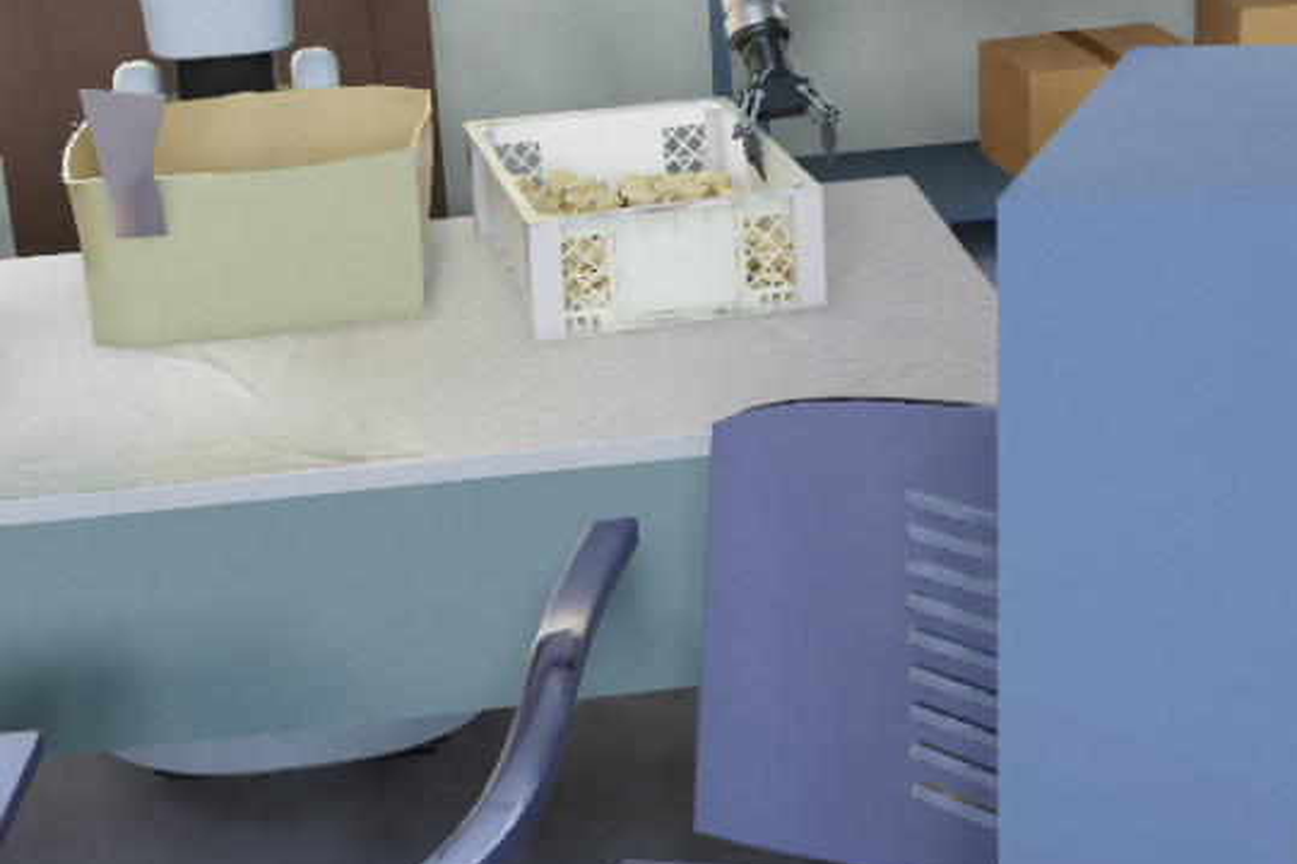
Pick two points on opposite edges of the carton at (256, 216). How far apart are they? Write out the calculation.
True size ≈ 37.9 cm
Opposite edges: (74, 219), (428, 215)
Apparent size = sqrt((428 - 74)^2 + (219 - 215)^2) = 354 px
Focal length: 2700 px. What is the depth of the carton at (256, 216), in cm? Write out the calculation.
Depth = focal length * true size / apparent size = 2700 * 37.9 / 354 = 289.1 cm
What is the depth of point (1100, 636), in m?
1.564
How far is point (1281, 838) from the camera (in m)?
1.593
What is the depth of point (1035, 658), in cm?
157.5
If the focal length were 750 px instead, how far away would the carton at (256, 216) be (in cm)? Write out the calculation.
Depth = focal length * true size / apparent size = 750 * 37.9 / 354 = 80.3 cm
